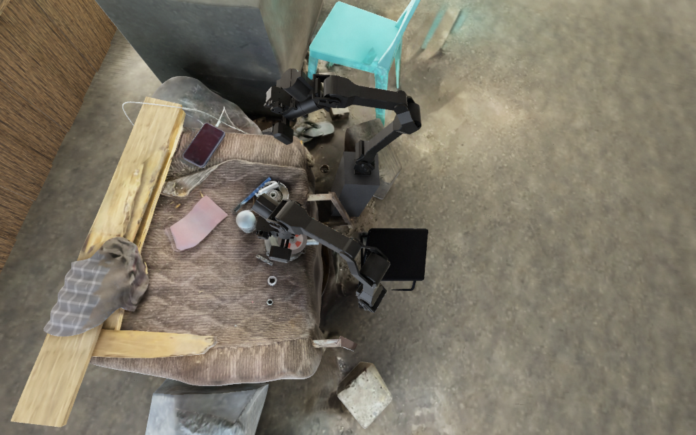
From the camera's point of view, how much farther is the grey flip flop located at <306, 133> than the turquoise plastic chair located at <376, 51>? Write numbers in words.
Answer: One foot.
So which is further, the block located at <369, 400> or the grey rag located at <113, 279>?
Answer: The block.
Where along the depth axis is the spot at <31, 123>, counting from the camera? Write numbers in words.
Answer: Five feet.
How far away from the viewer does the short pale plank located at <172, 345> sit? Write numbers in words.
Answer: Three feet.
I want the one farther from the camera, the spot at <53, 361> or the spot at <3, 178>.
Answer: The spot at <3, 178>.
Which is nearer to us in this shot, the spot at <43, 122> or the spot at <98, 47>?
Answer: The spot at <43, 122>.
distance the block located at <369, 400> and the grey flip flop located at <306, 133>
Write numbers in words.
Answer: Four feet.
